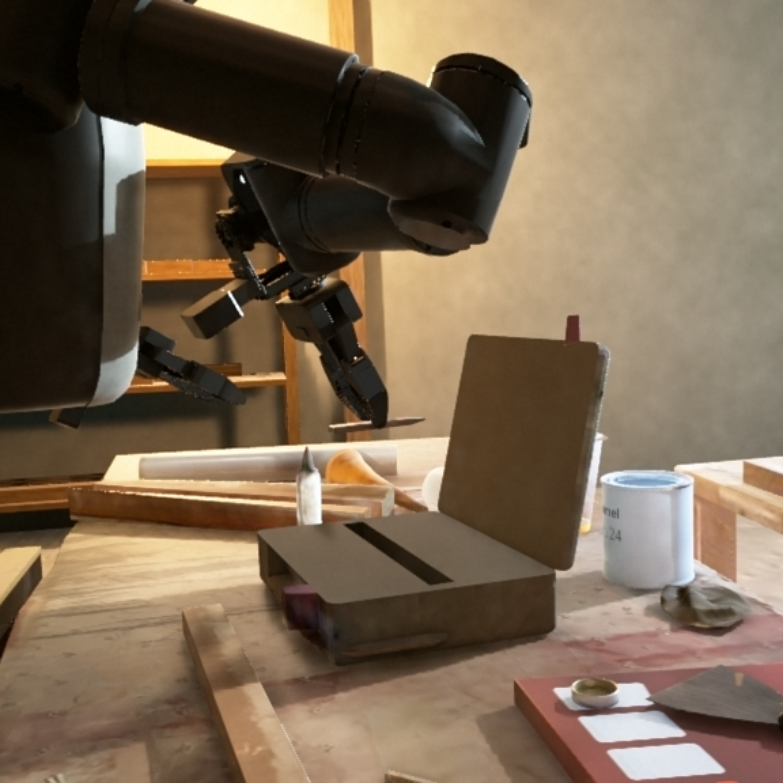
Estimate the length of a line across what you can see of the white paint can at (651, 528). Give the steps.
Real size: about 10.6 cm
Endpoints: (602, 530), (693, 528)
Apparent size = sqrt((693 - 602)^2 + (530 - 528)^2) = 91 px
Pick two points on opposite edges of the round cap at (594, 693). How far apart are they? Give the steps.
Real size: about 3.8 cm
Endpoints: (570, 693), (619, 693)
Apparent size = 619 - 570 = 49 px
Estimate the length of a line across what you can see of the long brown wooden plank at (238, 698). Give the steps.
Real size: about 4.7 cm
Endpoints: (210, 713), (262, 687)
Apparent size = sqrt((262 - 210)^2 + (713 - 687)^2) = 58 px
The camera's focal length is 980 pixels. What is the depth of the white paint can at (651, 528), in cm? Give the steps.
Depth = focal length * real size / apparent size = 980 * 10.6 / 91 = 114.2 cm
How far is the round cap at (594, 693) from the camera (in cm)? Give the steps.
Depth = focal length * real size / apparent size = 980 * 3.8 / 49 = 76.0 cm
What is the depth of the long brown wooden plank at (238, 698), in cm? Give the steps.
Depth = focal length * real size / apparent size = 980 * 4.7 / 58 = 79.4 cm
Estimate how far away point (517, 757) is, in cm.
74.5
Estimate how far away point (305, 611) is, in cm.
95.9
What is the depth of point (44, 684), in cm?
92.2
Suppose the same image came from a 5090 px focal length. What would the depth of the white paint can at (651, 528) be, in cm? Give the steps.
Depth = focal length * real size / apparent size = 5090 * 10.6 / 91 = 592.9 cm
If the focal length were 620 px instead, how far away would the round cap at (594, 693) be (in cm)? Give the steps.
Depth = focal length * real size / apparent size = 620 * 3.8 / 49 = 48.1 cm
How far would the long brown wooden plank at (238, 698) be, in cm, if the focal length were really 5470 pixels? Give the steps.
Depth = focal length * real size / apparent size = 5470 * 4.7 / 58 = 443.3 cm
